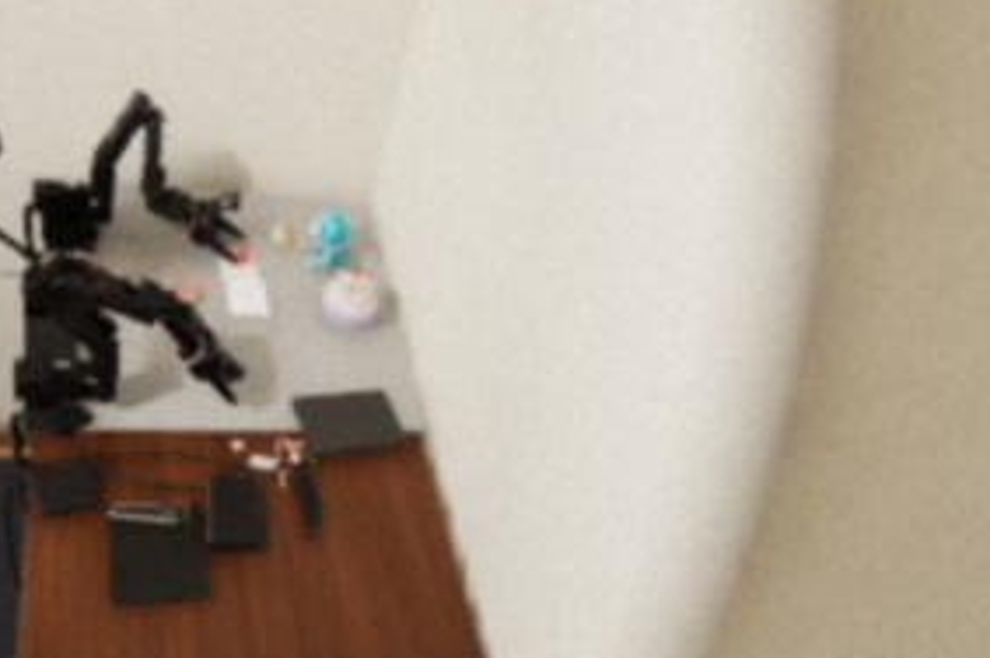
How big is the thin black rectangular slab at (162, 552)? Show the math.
Physical size ≈ 11.5 cm
Endpoints: (109, 555), (206, 550)
Size in the image = √((206 − 109)² + (555 − 550)²) = 97 px
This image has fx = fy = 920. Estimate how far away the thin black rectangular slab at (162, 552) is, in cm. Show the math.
Distance = focal length × physical size / size in the image = 920 × 11.5 / 97 = 109.1 cm
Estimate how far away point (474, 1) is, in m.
1.294
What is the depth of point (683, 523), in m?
0.797
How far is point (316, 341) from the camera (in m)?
1.487
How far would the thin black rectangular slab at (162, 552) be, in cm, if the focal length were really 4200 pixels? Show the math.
Distance = focal length × physical size / size in the image = 4200 × 11.5 / 97 = 497.9 cm
